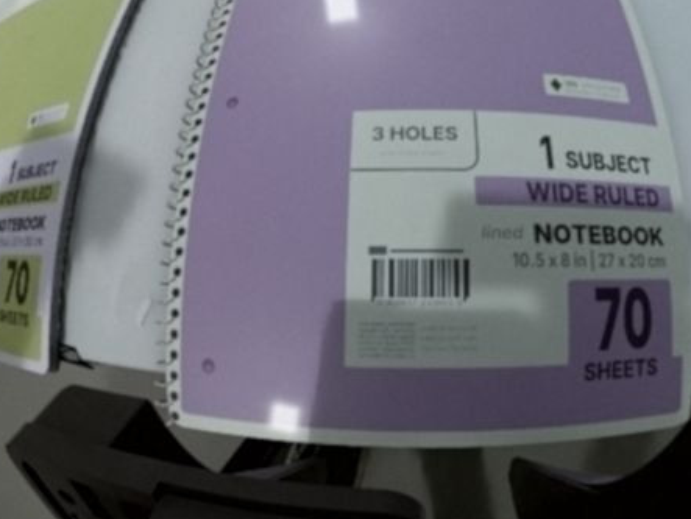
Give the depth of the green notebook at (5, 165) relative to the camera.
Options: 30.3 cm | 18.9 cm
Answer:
18.9 cm
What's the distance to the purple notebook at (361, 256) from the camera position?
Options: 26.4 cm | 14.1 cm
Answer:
14.1 cm
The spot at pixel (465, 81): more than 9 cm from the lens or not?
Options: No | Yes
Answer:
Yes
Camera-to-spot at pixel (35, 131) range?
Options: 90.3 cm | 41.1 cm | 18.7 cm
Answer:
18.7 cm
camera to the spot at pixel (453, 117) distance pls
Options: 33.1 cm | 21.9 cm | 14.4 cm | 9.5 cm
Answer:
14.4 cm
